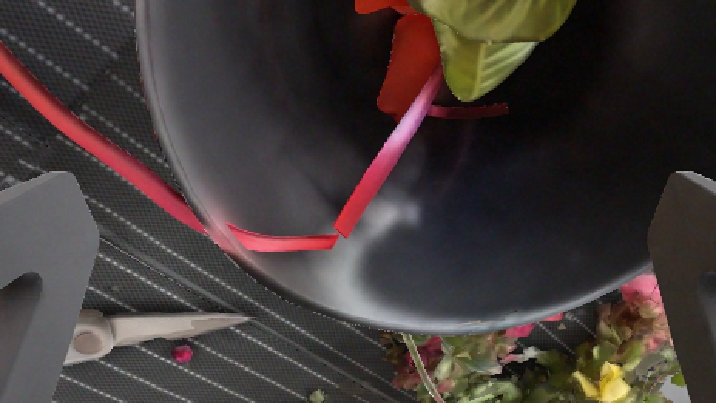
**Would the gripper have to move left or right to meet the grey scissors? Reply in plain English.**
The answer is left.

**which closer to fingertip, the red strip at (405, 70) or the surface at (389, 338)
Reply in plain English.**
The red strip at (405, 70) is closer.

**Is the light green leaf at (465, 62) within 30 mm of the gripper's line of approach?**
No.

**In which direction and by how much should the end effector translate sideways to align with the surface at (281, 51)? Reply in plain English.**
Something like 43 mm left.

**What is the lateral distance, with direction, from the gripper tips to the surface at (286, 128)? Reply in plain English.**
It comes to 39 mm left.

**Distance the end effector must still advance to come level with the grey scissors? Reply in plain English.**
Estimated 124 mm.

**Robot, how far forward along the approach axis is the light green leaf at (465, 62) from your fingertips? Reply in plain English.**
149 mm along the approach axis.

